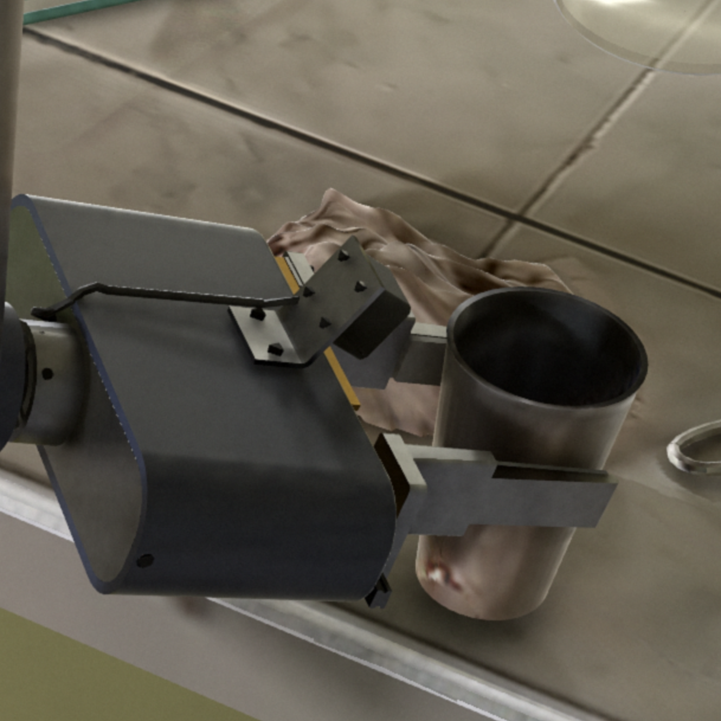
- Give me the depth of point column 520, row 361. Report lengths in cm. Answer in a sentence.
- The camera is separated from point column 520, row 361 by 101.8 cm.
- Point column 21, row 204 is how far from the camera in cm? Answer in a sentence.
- Seen from the camera, point column 21, row 204 lies at a depth of 96.3 cm.
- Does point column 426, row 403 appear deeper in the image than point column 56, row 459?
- yes
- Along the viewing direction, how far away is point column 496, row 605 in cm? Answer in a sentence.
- The distance from the camera to point column 496, row 605 comes out to 102.0 cm.
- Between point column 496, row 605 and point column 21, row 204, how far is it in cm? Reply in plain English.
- Straight-line distance, point column 21, row 204 to point column 496, row 605: 20.9 cm.
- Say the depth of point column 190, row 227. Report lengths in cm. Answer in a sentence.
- Relative to the camera, point column 190, row 227 sits at a depth of 97.9 cm.
